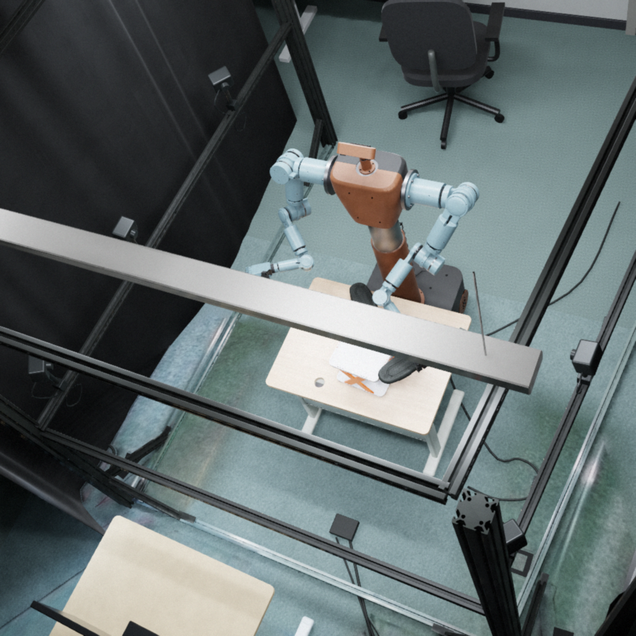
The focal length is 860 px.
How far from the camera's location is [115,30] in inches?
144.34

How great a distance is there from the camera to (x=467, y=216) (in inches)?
192.19

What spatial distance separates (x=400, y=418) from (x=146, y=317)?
1.621 m

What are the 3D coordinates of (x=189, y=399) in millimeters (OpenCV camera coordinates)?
(-307, 194, 2065)

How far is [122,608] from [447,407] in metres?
1.816

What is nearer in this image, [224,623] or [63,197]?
[224,623]

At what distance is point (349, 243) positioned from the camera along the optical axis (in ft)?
16.340

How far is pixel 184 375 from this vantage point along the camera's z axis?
4811 mm

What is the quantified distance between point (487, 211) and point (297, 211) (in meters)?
1.444

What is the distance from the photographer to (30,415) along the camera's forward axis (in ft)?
13.316

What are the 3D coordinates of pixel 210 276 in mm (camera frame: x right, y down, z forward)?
(-239, -92, 1923)

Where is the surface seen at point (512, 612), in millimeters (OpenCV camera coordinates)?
(585, 889, 2600)

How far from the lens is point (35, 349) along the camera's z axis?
2.229 m

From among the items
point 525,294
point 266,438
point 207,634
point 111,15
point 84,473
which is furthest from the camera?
point 525,294

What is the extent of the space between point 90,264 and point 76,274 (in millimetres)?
2109

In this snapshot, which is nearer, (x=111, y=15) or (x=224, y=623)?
(x=224, y=623)

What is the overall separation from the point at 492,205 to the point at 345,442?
1.602m

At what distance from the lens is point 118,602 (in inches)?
138.22

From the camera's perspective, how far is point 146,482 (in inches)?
177.88

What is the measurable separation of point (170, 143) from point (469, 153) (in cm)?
183.3

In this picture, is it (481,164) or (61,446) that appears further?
(481,164)

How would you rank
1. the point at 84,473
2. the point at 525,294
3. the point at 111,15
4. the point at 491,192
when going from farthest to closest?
the point at 491,192 > the point at 525,294 > the point at 84,473 > the point at 111,15

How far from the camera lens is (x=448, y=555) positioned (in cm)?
400.9
